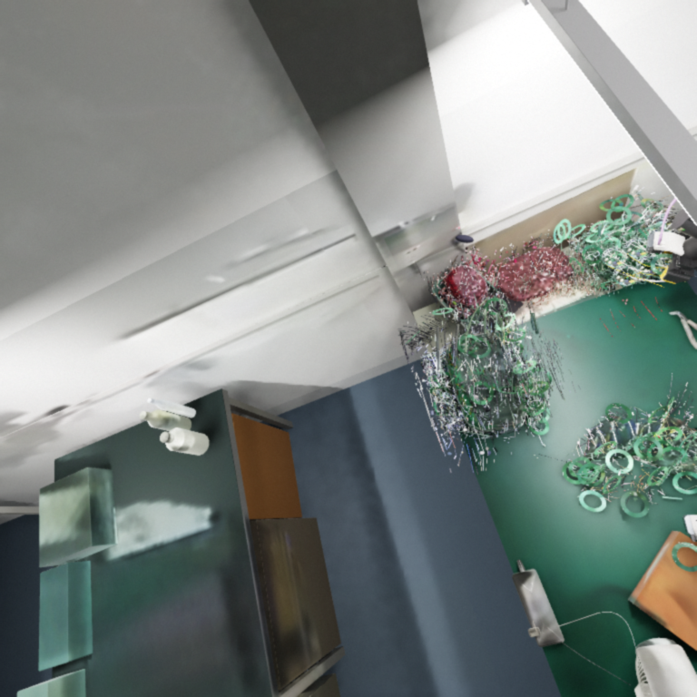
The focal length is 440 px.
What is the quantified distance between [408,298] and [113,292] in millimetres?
985

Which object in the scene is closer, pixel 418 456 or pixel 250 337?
pixel 250 337

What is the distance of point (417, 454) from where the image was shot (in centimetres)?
220.6

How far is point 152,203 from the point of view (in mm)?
1018

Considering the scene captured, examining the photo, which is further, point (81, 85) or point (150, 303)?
point (150, 303)

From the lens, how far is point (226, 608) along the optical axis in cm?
157.7

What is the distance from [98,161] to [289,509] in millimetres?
1766

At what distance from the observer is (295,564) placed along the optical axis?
1.90 meters

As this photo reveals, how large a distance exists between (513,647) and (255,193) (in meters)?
2.00

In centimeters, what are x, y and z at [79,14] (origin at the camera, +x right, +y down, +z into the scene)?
(-41.3, -51.3, 67.5)

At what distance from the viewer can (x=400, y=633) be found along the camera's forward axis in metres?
1.97

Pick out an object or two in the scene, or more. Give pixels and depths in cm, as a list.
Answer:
- orange box (676, 599): 108.9 cm

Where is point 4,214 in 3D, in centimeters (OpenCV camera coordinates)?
(-73.5, -28.6, 94.2)

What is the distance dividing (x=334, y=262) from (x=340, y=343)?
0.59 meters

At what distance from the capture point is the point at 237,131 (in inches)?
36.05

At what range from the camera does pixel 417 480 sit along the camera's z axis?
2166 millimetres

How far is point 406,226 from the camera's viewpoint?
1281 millimetres

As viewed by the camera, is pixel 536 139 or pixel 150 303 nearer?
pixel 536 139
